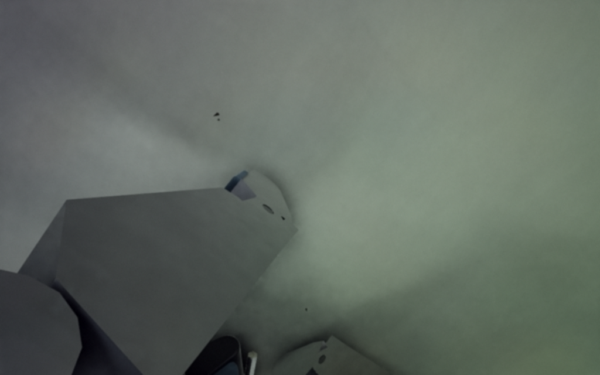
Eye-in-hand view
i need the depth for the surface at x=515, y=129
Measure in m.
0.108
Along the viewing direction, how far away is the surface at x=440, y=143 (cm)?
10.9
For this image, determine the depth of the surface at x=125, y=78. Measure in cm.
10.3
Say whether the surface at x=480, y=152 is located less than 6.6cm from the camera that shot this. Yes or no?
no
